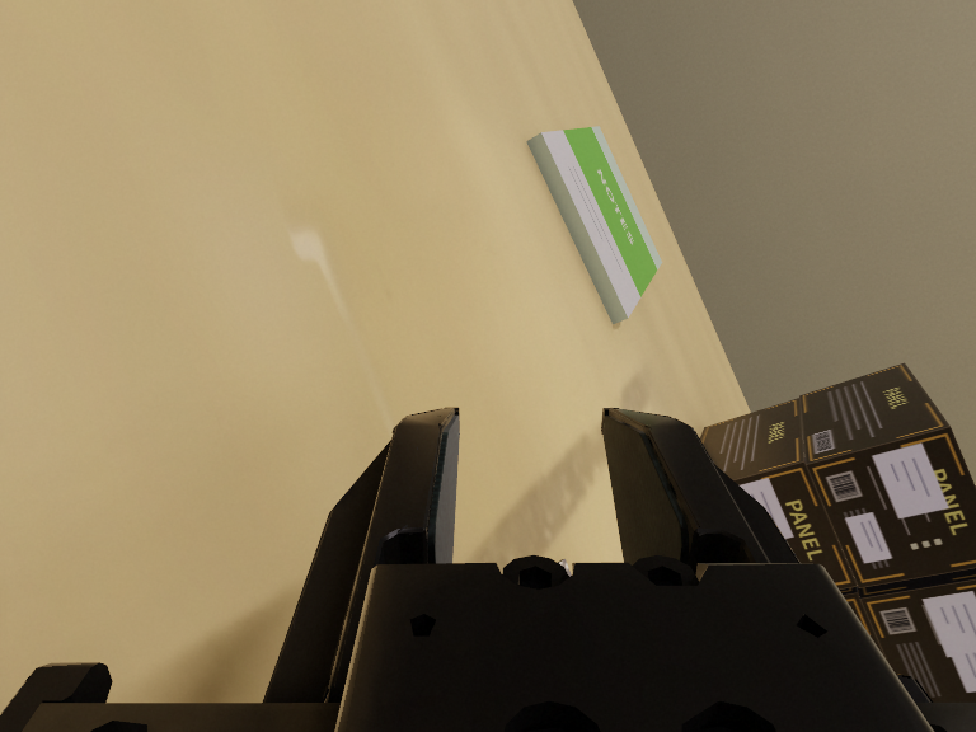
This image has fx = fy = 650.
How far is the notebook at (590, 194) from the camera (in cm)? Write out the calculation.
Real span ≈ 14.9 cm
Opposite edges: (561, 131), (640, 298)
Span in pixels = √((640 − 561)² + (298 − 131)²) = 185 px
Depth = focal length × real span / span in pixels = 650 × 14.9 / 185 = 52.4 cm
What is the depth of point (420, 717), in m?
0.037
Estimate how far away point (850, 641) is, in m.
0.042
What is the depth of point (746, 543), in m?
0.076
